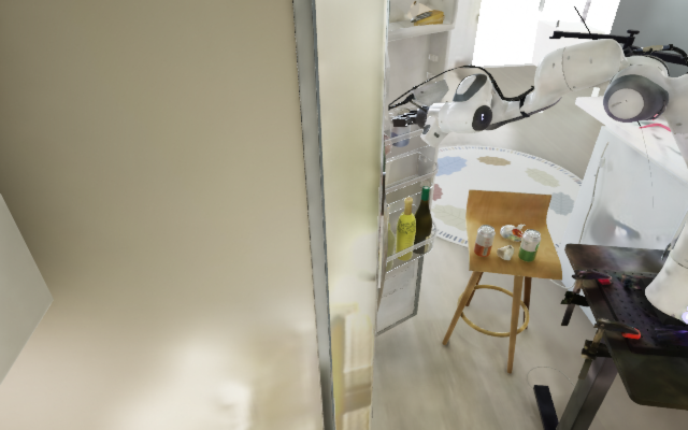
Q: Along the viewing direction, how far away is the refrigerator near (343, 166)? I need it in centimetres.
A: about 46.4 cm
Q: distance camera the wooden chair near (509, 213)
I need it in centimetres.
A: about 203.2 cm
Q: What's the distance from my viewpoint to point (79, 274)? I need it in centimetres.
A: about 51.7 cm
